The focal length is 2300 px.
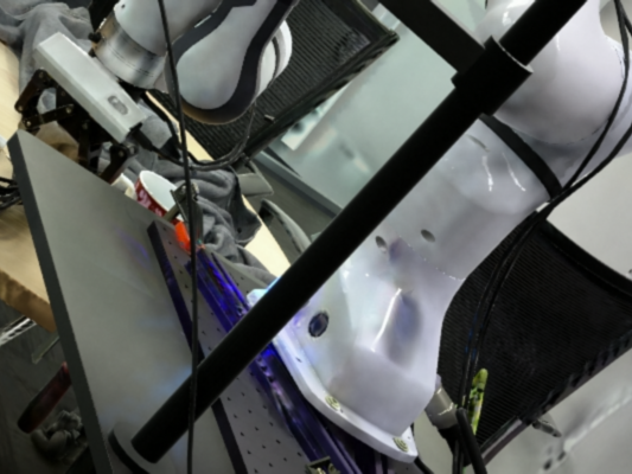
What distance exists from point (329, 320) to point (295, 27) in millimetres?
1853

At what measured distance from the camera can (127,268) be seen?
2.07 meters

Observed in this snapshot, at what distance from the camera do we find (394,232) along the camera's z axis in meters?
2.05

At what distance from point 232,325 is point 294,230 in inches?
62.36

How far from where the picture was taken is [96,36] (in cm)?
241.6

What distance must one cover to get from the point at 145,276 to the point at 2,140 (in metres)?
0.61

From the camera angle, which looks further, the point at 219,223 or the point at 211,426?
the point at 219,223

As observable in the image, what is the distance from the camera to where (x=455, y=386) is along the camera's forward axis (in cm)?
366.1

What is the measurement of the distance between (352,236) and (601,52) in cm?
40.5

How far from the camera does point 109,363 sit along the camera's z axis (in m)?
1.87

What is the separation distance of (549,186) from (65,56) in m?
0.58

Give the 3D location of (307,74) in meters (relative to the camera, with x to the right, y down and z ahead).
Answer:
(-0.014, -0.269, 3.798)

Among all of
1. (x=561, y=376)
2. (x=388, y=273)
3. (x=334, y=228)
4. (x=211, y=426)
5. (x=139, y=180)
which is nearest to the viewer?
(x=334, y=228)

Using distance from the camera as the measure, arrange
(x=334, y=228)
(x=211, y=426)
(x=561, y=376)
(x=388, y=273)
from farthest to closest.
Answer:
(x=561, y=376)
(x=388, y=273)
(x=211, y=426)
(x=334, y=228)

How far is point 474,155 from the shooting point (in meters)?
2.05

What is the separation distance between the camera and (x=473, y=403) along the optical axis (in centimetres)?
219.0

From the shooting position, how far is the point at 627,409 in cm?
381.2

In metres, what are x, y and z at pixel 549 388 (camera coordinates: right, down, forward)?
(0.379, 0.245, 3.731)

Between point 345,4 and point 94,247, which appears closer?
point 94,247

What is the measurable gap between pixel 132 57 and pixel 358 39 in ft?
4.70

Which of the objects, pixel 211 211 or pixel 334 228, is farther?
pixel 211 211

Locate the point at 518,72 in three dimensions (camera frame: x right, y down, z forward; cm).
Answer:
(14.5, -11.7, 164.4)

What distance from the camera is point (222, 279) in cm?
211.6
